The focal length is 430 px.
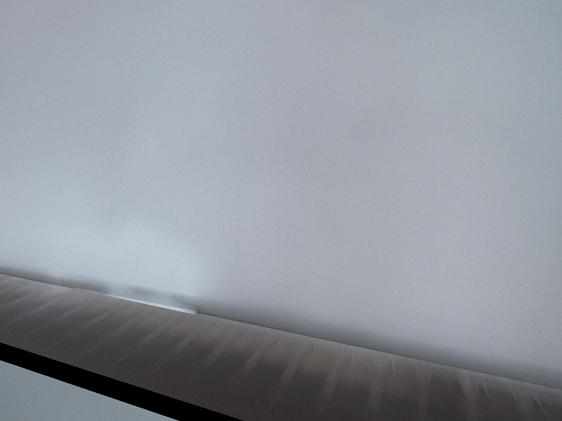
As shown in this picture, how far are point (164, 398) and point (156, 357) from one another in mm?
52

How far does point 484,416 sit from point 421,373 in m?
0.06

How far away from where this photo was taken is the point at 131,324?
1.375 feet

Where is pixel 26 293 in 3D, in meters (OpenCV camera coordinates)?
(-0.280, 0.091, 0.468)

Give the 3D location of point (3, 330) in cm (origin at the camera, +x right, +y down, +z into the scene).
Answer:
(-25.5, 11.0, 39.1)

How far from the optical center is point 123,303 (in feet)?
1.51

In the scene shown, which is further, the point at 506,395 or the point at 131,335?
the point at 131,335

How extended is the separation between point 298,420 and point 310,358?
8.1 cm

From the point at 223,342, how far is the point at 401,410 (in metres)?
0.17

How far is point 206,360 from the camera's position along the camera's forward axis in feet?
1.21

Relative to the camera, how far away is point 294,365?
0.37m

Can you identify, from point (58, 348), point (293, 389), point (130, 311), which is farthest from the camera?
point (130, 311)

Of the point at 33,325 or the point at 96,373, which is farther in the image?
the point at 33,325

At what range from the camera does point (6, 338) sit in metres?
0.38

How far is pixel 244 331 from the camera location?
0.42m

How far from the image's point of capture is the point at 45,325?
15.92 inches

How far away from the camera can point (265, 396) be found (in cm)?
32.8

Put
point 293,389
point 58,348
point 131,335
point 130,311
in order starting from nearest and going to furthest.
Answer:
point 293,389 < point 58,348 < point 131,335 < point 130,311

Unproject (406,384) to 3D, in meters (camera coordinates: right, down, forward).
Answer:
(0.105, 0.146, 0.356)

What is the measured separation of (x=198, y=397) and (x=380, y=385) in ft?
0.49

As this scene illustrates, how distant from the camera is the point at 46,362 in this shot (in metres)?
0.36

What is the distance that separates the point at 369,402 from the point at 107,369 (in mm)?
211

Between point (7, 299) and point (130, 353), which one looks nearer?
point (130, 353)
